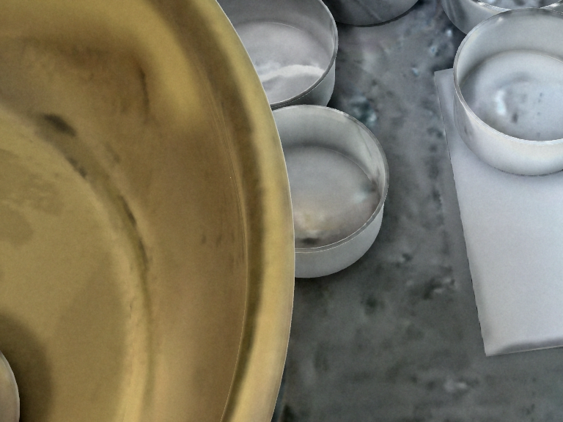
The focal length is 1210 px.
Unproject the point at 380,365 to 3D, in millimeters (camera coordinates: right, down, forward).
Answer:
(24, 38, 298)

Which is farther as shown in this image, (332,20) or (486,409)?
(332,20)

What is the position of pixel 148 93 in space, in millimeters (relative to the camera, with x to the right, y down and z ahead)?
(-27, -24, 245)

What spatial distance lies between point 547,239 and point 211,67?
134 millimetres

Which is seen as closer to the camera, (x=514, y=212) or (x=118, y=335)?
(x=118, y=335)

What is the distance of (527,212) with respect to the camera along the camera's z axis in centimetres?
31.3

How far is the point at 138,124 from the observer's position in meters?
0.248

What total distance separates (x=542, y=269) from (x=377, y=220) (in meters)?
0.044

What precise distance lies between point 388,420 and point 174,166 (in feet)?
0.296

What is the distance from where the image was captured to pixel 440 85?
333mm

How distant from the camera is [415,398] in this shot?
0.293 metres

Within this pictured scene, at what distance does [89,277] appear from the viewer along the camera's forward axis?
0.242m

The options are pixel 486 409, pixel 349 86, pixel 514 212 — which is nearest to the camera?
pixel 486 409

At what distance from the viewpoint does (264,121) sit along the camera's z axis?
199 mm

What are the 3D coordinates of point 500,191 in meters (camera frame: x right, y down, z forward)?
(0.057, -0.005, 0.316)

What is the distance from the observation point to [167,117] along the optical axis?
0.794 ft

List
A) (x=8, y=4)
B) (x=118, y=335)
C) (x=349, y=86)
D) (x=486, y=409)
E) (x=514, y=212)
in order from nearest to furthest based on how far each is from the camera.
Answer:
(x=118, y=335) → (x=8, y=4) → (x=486, y=409) → (x=514, y=212) → (x=349, y=86)

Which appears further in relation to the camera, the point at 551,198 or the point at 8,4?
the point at 551,198

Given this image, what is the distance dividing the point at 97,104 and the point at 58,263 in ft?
0.114

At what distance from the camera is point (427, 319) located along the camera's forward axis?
0.993 ft

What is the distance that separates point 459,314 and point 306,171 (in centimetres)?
5.6

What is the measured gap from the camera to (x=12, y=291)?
242 mm
